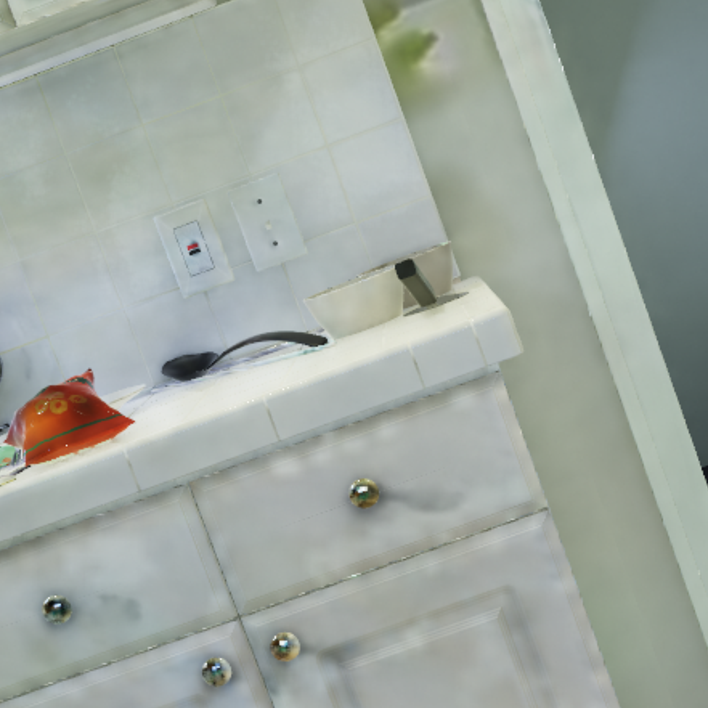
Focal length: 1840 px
<question>Compute the depth of the spot at pixel (567, 241) in camera coordinates. I need it in feet.</question>
<answer>8.1</answer>
<question>The black ladle at (188, 371) is how far from the spot at pixel (384, 606) in feet?</question>
<answer>2.2</answer>
<question>Say the depth of the spot at pixel (615, 301). I need it in feet.</question>
<answer>8.1</answer>
<question>whats closer to the camera the black ladle at (188, 371) or the red snack bag at (76, 410)</question>
<answer>red snack bag</answer>
<question>How far is the spot at pixel (593, 612) from me, looking through this camera in feet?</question>
<answer>8.3</answer>
<question>What distance is the drawer at (85, 583) from the camera at in feet?</question>
<answer>6.3</answer>
